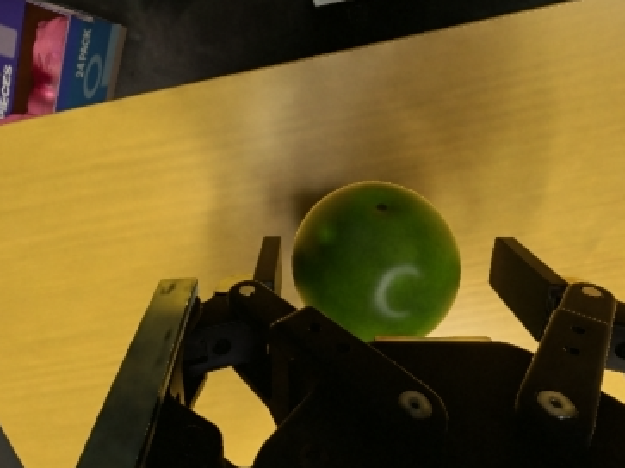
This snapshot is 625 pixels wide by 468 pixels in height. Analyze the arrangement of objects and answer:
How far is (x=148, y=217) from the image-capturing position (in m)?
0.189

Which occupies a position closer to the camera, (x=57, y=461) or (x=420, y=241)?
(x=420, y=241)

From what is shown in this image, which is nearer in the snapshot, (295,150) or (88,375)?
(295,150)

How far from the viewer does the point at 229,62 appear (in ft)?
2.736

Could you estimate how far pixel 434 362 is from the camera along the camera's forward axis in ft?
0.309

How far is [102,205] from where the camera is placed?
7.32 inches

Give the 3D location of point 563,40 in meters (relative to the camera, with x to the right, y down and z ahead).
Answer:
(0.108, -0.085, 0.160)

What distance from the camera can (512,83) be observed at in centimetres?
16.7

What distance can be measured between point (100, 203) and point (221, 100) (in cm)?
7.9

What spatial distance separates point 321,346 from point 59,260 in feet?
0.561

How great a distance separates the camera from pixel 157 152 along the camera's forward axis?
17.6cm

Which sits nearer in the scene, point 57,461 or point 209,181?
point 209,181

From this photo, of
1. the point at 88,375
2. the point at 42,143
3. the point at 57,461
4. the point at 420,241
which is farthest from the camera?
the point at 57,461

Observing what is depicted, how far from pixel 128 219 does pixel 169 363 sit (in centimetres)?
12.5

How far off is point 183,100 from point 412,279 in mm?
122

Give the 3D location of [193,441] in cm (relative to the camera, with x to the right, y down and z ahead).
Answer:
(-2.1, 3.6, 7.3)

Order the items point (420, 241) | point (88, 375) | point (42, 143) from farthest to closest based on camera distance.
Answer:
point (88, 375), point (42, 143), point (420, 241)

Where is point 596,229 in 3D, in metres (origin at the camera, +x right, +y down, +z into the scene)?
(0.141, -0.004, 0.198)

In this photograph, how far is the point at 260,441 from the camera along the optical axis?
252 millimetres

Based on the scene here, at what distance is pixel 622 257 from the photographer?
205 mm

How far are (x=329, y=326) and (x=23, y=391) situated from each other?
229 millimetres

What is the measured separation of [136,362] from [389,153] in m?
0.136

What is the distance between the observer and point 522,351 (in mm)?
97
